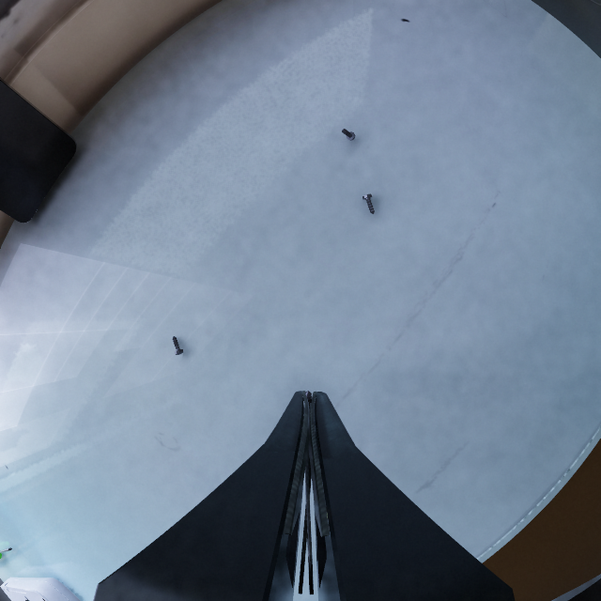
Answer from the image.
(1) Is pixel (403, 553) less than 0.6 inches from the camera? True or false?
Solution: False.
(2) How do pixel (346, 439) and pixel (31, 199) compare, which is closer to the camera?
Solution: pixel (346, 439)
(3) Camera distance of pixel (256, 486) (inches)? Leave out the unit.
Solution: 1.8
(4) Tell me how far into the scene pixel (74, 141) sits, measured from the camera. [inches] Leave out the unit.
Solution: 5.6
